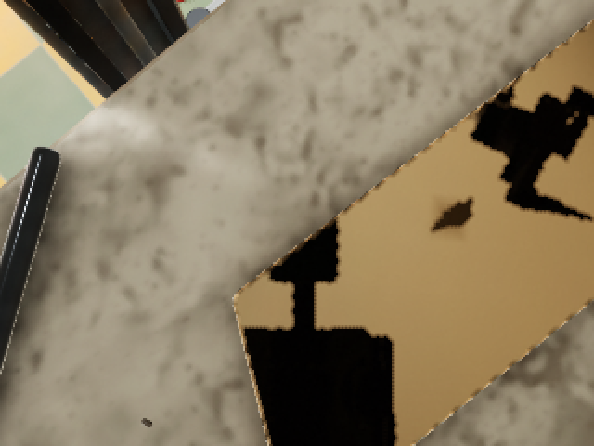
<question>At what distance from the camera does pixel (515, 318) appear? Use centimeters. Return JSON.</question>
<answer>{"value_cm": 15.0}</answer>
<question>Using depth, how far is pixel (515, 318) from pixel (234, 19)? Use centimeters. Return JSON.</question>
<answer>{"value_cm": 11.5}</answer>
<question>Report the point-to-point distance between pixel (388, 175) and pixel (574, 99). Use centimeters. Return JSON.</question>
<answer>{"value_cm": 5.4}</answer>
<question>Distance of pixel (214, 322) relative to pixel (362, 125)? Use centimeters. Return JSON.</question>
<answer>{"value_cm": 6.9}</answer>
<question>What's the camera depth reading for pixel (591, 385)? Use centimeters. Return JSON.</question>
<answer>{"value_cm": 15.2}</answer>
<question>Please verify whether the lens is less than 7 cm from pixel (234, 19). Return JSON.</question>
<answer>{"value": false}</answer>
